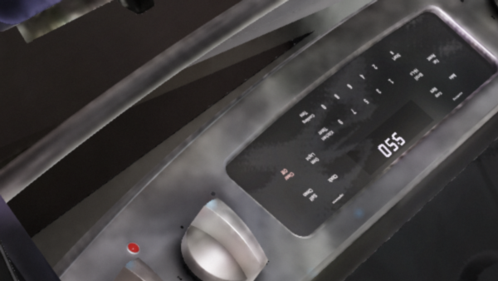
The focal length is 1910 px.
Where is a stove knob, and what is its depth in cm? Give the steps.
Location: (223, 253)
Endpoints: (196, 276), (246, 226)
Span in pixels = sqrt((246 - 196)^2 + (276 - 226)^2) = 71 px
Actual span: about 4.4 cm
Depth = focal length * actual span / span in pixels = 1910 * 4.4 / 71 = 118.4 cm
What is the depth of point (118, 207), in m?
1.204
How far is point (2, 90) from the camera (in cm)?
228.8
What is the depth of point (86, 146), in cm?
175.1
